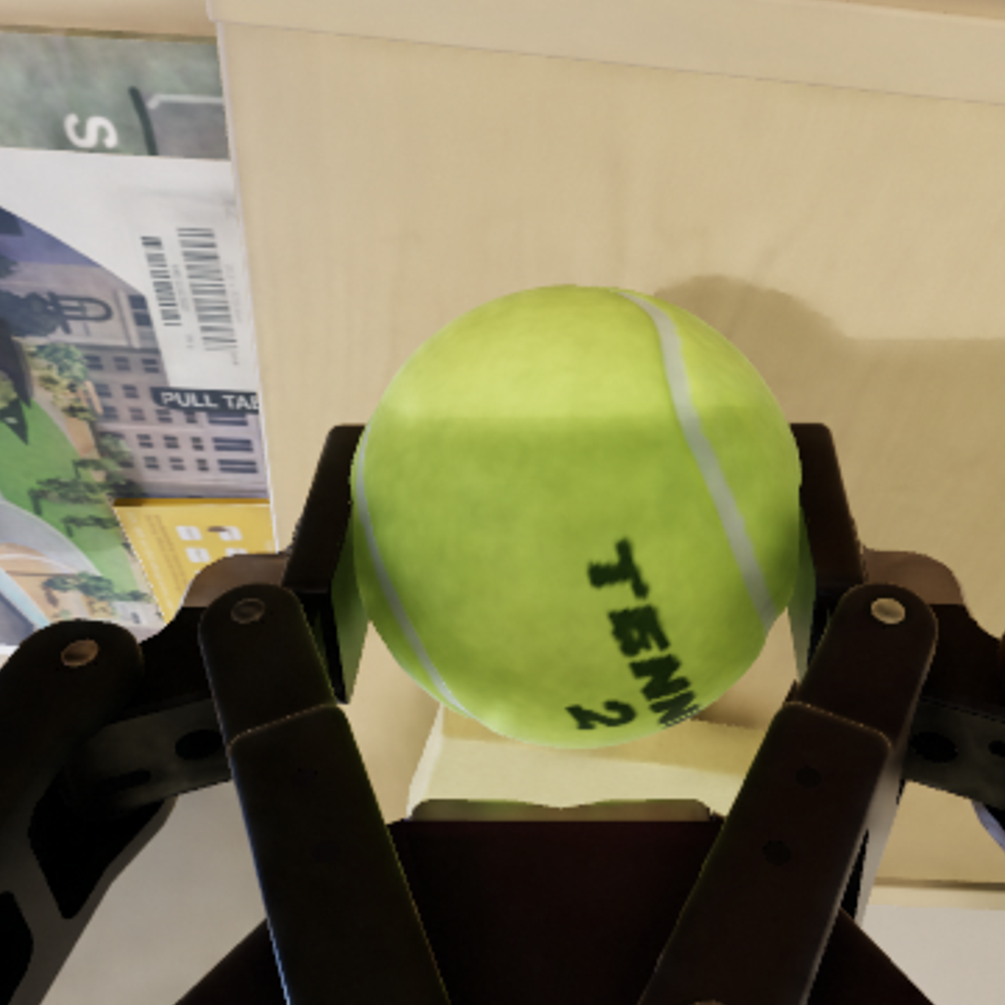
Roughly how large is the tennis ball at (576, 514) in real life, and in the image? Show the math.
Real span ≈ 6.1 cm
Endpoints: (576, 283), (576, 748)
Span in pixels = 748 − 283 = 465 px
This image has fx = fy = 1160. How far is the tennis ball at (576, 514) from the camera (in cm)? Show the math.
Depth = focal length × real span / span in pixels = 1160 × 6.1 / 465 = 15.2 cm
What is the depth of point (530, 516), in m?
0.14
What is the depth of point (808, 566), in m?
0.15
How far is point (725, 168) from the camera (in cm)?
24.5
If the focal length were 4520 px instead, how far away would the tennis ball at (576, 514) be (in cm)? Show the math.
Depth = focal length × real span / span in pixels = 4520 × 6.1 / 465 = 59.3 cm
